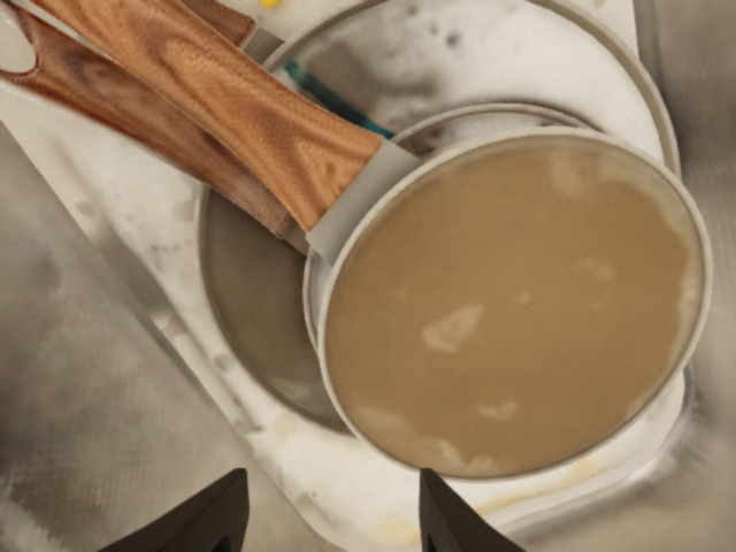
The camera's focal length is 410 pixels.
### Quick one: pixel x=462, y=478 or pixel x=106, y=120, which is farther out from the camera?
pixel x=462, y=478

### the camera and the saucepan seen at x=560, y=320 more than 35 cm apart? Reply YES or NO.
NO

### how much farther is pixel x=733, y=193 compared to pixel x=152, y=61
approximately 8.5 cm

